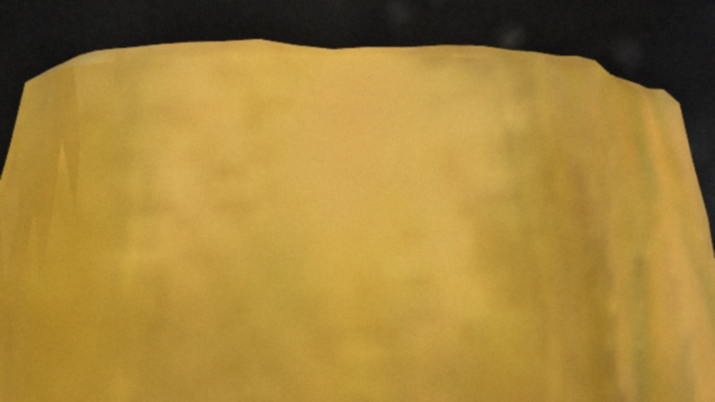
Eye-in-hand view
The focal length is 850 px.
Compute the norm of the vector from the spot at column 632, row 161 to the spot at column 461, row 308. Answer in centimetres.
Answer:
roughly 2.0cm
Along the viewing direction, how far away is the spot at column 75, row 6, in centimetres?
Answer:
roughly 10.4cm
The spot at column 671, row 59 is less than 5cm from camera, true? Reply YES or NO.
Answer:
NO
